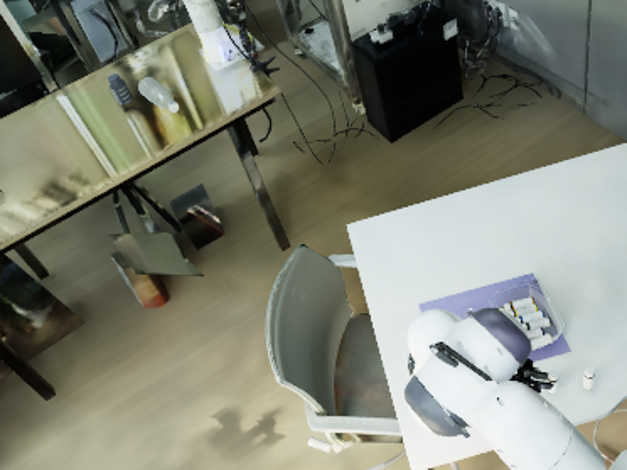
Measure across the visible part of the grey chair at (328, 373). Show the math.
Physical size ≈ 59.6 cm
Edge pixels: (296, 247), (348, 446)
Size in pixels = √((348 - 296)² + (446 - 247)²) = 206 px
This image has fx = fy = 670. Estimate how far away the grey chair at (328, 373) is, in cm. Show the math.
Depth = focal length · physical size / size in pixels = 670 · 59.6 / 206 = 193.8 cm
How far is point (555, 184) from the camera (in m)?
2.064
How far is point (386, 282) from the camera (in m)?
1.945
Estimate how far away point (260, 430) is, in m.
2.525
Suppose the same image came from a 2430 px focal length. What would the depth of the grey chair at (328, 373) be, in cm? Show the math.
Depth = focal length · physical size / size in pixels = 2430 · 59.6 / 206 = 703.0 cm
